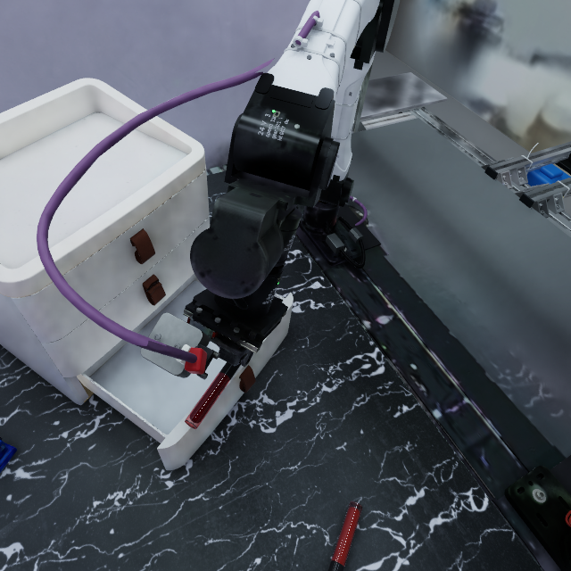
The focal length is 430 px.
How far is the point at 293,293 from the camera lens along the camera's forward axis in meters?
0.717

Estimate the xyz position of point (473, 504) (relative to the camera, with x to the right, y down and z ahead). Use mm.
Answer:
(229, 267, 529)

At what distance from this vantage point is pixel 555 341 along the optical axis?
27.53 inches

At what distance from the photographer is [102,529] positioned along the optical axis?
481mm

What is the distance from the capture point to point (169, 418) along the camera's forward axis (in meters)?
0.557

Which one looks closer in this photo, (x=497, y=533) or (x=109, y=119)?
(x=497, y=533)

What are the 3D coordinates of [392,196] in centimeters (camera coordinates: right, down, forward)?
(22.2, -18.5, 90.4)

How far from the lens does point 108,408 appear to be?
0.569 meters

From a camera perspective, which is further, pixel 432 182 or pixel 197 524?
pixel 432 182

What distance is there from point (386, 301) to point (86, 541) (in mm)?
527

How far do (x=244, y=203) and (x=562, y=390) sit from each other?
0.593 m

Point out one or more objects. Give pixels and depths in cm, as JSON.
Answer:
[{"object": "dark red lip gloss tube", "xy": [202, 412], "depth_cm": 46.6}]

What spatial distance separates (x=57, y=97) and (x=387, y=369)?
0.561 metres

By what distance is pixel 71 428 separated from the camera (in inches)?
21.58

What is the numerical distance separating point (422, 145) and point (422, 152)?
0.027 meters

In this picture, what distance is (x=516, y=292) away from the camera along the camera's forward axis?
0.761 metres

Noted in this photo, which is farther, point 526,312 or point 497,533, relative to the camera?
point 526,312

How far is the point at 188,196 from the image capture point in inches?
20.67
